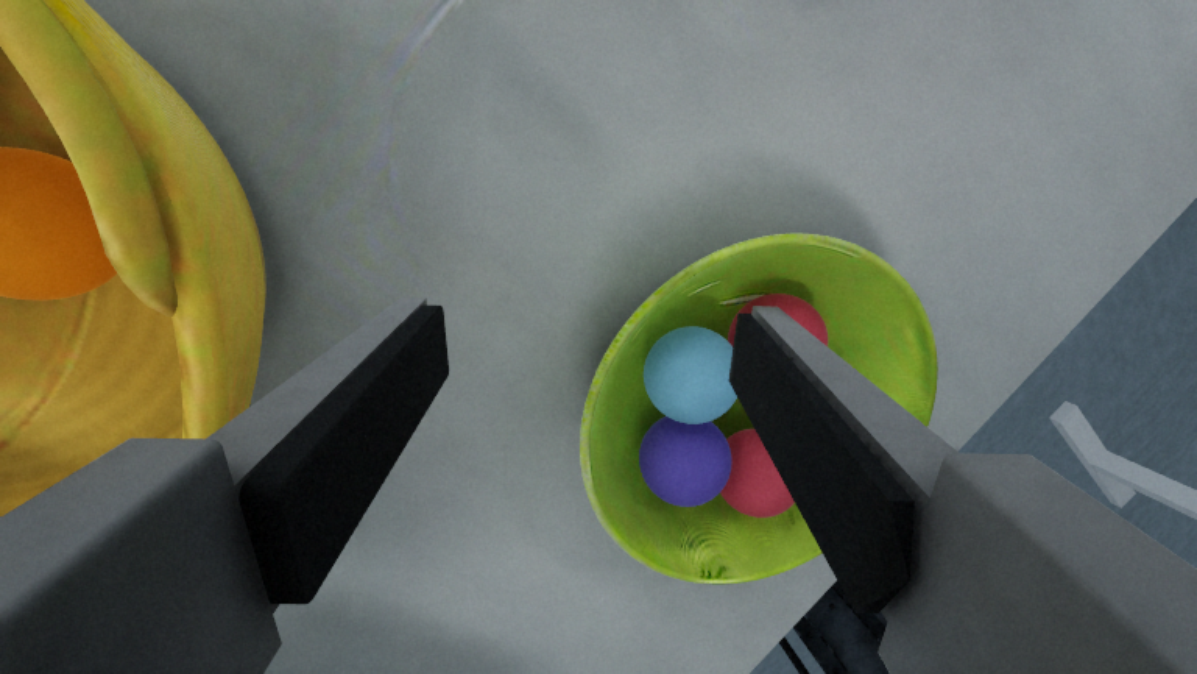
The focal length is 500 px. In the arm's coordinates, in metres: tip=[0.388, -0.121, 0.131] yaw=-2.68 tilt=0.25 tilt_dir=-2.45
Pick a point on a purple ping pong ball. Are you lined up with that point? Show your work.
Purple ping pong ball: pixel (691, 465)
Where the gripper would land: (514, 238)
Offset right in the image ≈ 0.062 m
Offset up in the image ≈ -0.084 m
Image right, in the arm's axes = (cos(yaw), sin(yaw)) = (cos(-2.68), sin(-2.68)) = (-0.895, -0.445)
Image up, in the arm's axes = (-sin(yaw), cos(yaw)) = (0.445, -0.895)
Move = offset right × image right + offset up × image up = 0.062 × (-0.895, -0.445) + (-0.084) × (0.445, -0.895) = (-0.093, 0.048) m
New position = tip + move = (0.388, -0.121) + (-0.093, 0.048) = (0.295, -0.073) m
Length of the move = √((-0.093)² + 0.048²) = 0.105 m
Lined up (within 0.02 m)? 0.105 ≥ 0.02, so no
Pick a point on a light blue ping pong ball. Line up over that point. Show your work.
Light blue ping pong ball: pixel (669, 378)
Where the gripper would land: (514, 238)
Offset right in the image ≈ 0.052 m
Offset up in the image ≈ -0.047 m
Image right, in the arm's axes = (cos(yaw), sin(yaw)) = (cos(-2.68), sin(-2.68)) = (-0.895, -0.445)
Image up, in the arm's axes = (-sin(yaw), cos(yaw)) = (0.445, -0.895)
Move = offset right × image right + offset up × image up = 0.052 × (-0.895, -0.445) + (-0.047) × (0.445, -0.895) = (-0.067, 0.019) m
New position = tip + move = (0.388, -0.121) + (-0.067, 0.019) = (0.321, -0.102) m
Length of the move = √((-0.067)² + 0.019²) = 0.070 m
Lined up to begin with (within 0.02 m)? 0.070 ≥ 0.02, so no
